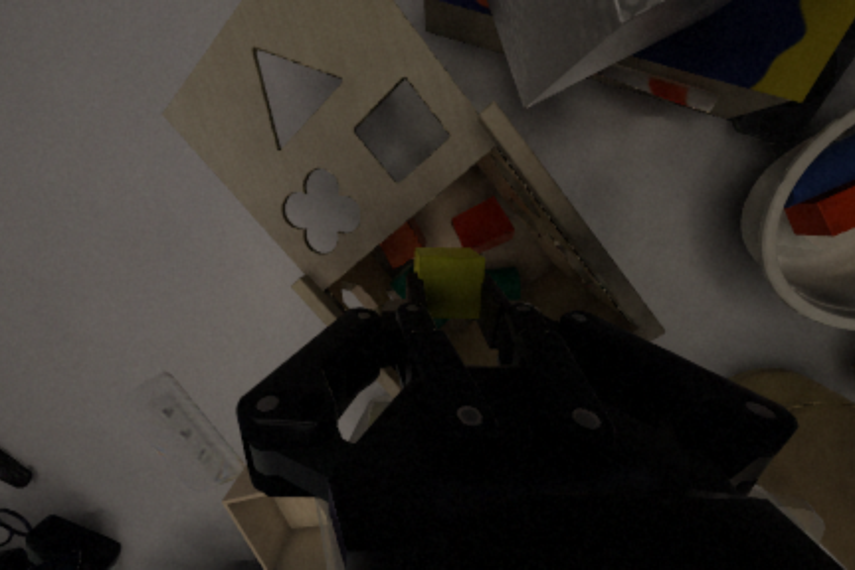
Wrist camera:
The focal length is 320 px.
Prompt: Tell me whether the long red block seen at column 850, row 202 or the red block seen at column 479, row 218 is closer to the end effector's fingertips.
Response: That's the red block.

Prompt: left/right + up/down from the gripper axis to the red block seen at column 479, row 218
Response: You'd move 4.2 cm to the right and 1.4 cm up.

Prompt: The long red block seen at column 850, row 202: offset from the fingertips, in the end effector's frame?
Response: In the gripper frame, the offset from the fingertips to the long red block seen at column 850, row 202 is 28.4 cm to the right, 3.1 cm up and 7.1 cm forward.

